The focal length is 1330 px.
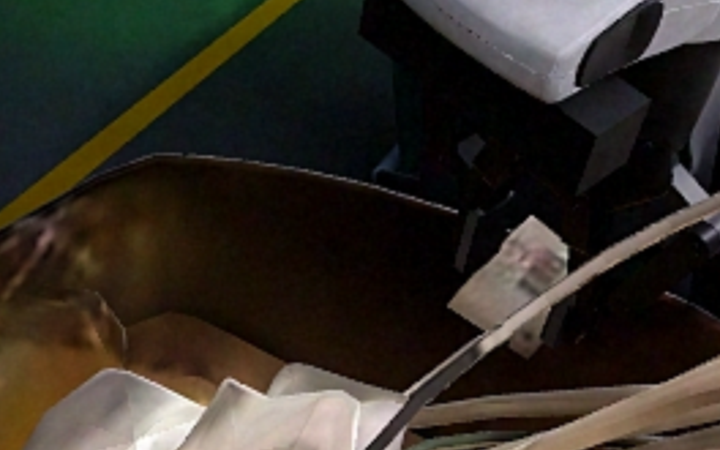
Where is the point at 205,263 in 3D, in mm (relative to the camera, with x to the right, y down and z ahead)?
(-85, 21, 728)

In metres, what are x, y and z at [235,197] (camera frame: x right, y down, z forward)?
(-0.066, -0.014, 0.700)

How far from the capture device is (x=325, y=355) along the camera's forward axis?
73.3 cm

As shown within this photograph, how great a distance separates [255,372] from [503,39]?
404 mm

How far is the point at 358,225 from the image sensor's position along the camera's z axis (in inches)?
26.80

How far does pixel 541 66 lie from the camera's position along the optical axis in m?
0.36

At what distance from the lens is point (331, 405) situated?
0.23 m

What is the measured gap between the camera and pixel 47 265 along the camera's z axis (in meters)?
0.67

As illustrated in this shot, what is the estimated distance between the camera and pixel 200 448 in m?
0.22

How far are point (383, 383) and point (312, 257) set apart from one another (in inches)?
3.17

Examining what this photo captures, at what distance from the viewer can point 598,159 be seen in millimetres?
382

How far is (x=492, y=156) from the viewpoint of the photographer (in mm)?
500

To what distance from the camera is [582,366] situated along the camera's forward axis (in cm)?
64.6

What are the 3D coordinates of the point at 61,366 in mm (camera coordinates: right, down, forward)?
(-148, 70, 649)
